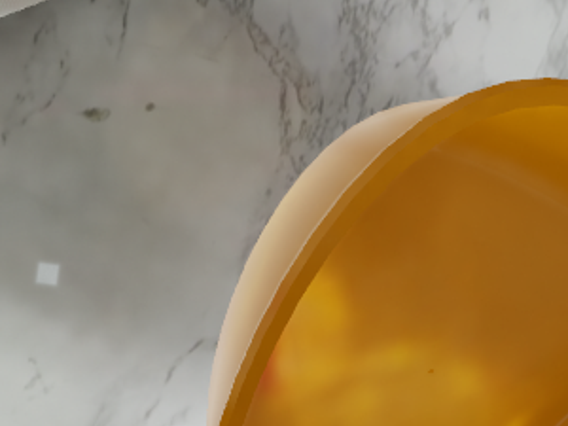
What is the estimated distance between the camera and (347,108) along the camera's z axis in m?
0.213

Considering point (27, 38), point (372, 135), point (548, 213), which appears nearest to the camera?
point (372, 135)

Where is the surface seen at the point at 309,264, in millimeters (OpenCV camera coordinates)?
(2, 5, 68)

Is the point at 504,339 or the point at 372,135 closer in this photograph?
the point at 372,135

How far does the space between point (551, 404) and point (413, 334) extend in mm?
41

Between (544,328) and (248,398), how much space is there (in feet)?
0.245

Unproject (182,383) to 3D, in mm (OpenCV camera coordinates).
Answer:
(-36, 60, 230)

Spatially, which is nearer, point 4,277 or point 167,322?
point 4,277

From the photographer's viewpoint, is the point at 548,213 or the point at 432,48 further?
the point at 432,48

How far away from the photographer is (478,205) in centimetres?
10.9

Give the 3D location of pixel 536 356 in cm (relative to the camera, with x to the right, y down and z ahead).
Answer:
(4.6, 2.7, 12.9)

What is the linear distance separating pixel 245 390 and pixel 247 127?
14.1cm

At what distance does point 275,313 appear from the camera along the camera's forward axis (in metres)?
0.069

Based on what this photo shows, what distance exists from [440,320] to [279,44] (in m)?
0.111

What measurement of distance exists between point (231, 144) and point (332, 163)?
128 mm

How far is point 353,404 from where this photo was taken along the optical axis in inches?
4.61

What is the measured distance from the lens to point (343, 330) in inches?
4.31

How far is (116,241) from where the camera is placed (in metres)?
0.205

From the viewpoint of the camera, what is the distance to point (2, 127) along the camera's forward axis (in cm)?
18.2

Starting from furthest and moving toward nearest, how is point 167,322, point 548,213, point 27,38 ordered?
1. point 167,322
2. point 27,38
3. point 548,213

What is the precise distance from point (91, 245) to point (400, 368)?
118 mm

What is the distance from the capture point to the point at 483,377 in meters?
0.126

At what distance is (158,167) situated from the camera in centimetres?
20.0
